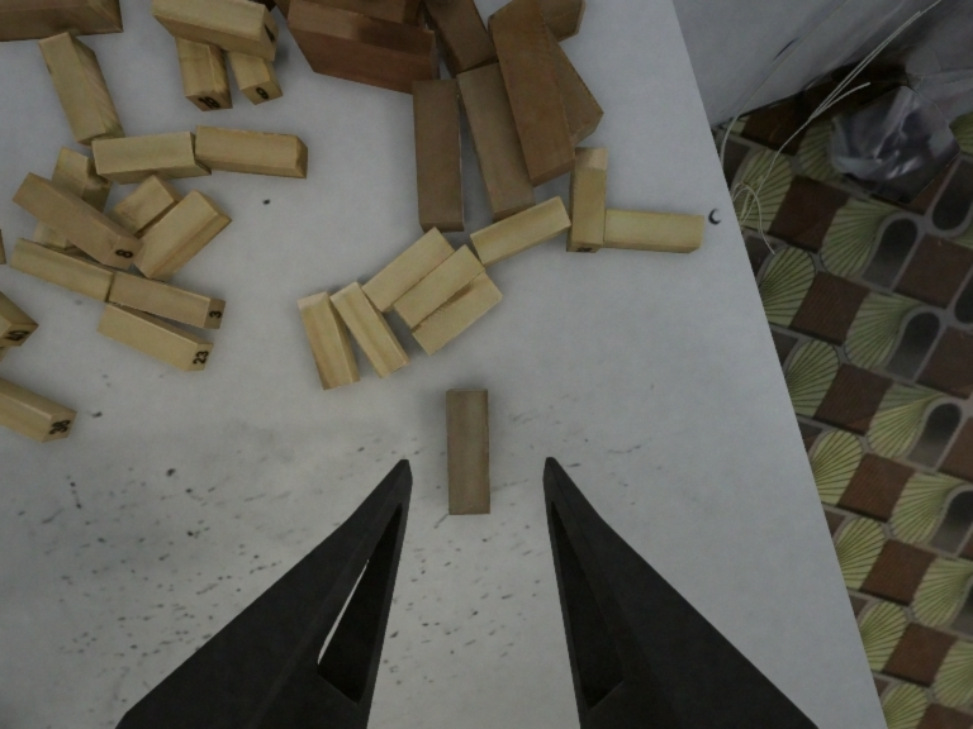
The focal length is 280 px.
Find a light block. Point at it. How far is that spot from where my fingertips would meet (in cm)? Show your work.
Where the fingertips would meet: pixel (476, 470), depth ≈ 11.3 cm
Light block: pixel (408, 310), depth ≈ 14.8 cm
Forward = object depth - fingertip depth = 14.8 - 11.3 = 3.5 cm
Right of the fingertips ≈ -3.7 cm
Down from the fingertips ≈ -7.0 cm
Straight-line distance = √(forward² + right² + down²) = √(3.5² + (-3.7)² + (-7.0)²) = 8.7 cm
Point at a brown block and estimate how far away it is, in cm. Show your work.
Location: (469, 472)
Edge pixels: (467, 388), (469, 515)
Span in the image = √((469 - 467)² + (515 - 388)²) = 127 px
Real span ≈ 6.8 cm
Distance = focal length · real span / span in the image = 280 · 6.8 / 127 = 15.0 cm
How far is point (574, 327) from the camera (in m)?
0.159
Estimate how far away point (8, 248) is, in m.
0.154
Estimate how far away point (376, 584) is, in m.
0.090
